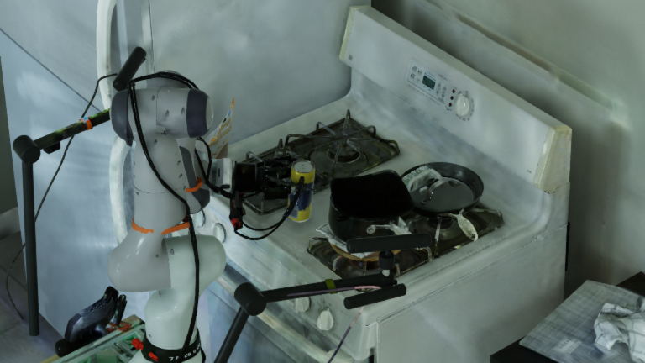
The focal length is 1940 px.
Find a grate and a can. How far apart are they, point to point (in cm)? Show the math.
Grate: pixel (491, 211), depth ≈ 462.4 cm
Can: pixel (305, 171), depth ≈ 455.0 cm
Gap across the image ≈ 45.4 cm
Depth gap = 462.4 - 455.0 = 7.4 cm
Straight-line distance = √(gap across the image² + depth gap²) = √(45.4² + 7.4²) = 46.0 cm
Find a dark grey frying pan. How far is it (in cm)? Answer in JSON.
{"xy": [448, 170], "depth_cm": 471.4}
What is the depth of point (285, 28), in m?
4.90
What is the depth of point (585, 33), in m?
4.60
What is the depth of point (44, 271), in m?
5.55
